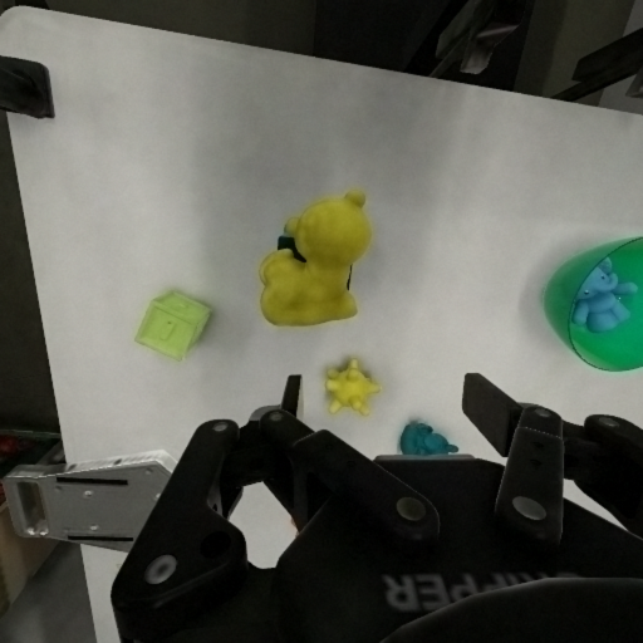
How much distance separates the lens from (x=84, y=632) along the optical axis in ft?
2.855

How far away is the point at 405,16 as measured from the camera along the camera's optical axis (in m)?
0.741

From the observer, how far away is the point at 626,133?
0.349m

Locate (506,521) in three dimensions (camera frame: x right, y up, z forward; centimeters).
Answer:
(3.9, -4.2, 6.5)

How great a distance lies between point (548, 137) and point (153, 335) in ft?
1.615

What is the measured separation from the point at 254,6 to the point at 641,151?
103.0 centimetres

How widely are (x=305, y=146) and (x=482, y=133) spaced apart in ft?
0.644

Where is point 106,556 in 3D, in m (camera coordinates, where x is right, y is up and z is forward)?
(-0.358, -0.392, 0.515)

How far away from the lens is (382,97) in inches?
12.84

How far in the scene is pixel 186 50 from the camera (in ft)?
1.001

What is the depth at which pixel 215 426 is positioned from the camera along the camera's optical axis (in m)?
0.104

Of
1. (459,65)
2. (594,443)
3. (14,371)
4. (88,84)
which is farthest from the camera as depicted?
(14,371)

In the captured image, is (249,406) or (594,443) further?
(249,406)

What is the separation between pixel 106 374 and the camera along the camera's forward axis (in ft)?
1.347

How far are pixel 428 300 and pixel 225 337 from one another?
26.8 cm

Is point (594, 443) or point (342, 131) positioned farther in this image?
point (342, 131)

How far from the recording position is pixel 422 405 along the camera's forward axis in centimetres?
45.1
